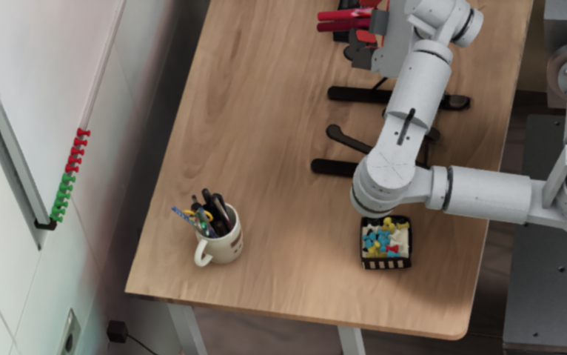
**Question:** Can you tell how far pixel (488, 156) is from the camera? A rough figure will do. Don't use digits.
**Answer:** Three hundred eighty-five centimetres.

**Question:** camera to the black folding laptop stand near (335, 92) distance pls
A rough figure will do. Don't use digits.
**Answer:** Three hundred ninety-five centimetres.

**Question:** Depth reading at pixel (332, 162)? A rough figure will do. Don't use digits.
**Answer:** Three hundred eighty-seven centimetres.

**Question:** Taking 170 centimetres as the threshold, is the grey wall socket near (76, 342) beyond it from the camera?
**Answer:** Yes.

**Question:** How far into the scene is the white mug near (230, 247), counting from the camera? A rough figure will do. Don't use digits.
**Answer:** Three hundred seventy-five centimetres.

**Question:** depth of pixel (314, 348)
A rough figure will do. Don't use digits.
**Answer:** Four hundred fifty-four centimetres.

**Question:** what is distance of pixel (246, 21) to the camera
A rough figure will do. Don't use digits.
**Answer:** Four hundred eight centimetres.

